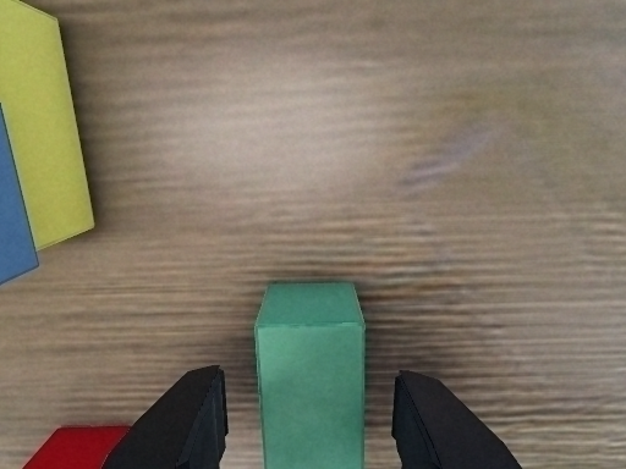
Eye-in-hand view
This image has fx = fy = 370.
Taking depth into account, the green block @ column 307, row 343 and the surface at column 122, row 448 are 4.6 cm apart.
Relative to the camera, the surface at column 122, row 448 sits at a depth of 7.6 cm.
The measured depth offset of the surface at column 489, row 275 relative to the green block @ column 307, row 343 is 2.6 cm.
